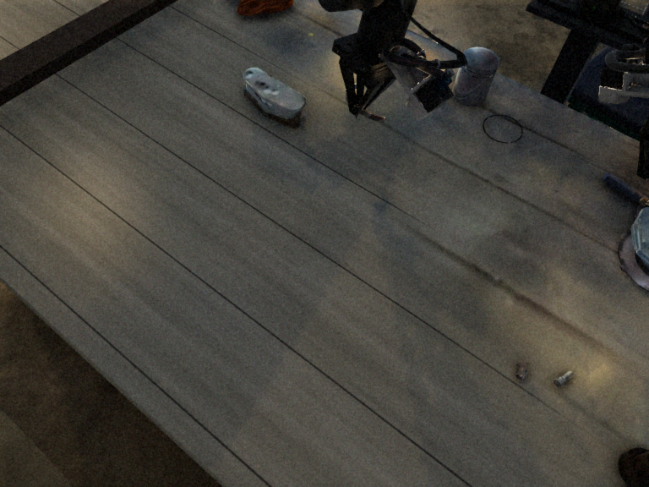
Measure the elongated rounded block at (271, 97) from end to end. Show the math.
Actual span ≈ 11.1 cm
Opposite edges: (242, 80), (306, 119)
Span in the image = sqrt((306 - 242)^2 + (119 - 80)^2) = 75 px
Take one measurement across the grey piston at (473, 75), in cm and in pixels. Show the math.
Actual span ≈ 5.4 cm
Opposite edges: (458, 71), (492, 82)
Span in the image = sqrt((492 - 458)^2 + (82 - 71)^2) = 36 px
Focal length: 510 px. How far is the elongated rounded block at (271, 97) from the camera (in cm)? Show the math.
Depth = focal length * actual span / span in the image = 510 * 11.1 / 75 = 75.5 cm
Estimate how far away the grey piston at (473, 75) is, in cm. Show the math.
Depth = focal length * actual span / span in the image = 510 * 5.4 / 36 = 76.5 cm
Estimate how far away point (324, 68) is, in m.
0.83
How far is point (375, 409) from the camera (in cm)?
53.5
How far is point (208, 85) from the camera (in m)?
0.80
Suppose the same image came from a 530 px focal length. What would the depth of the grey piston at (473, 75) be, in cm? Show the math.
Depth = focal length * actual span / span in the image = 530 * 5.4 / 36 = 79.5 cm
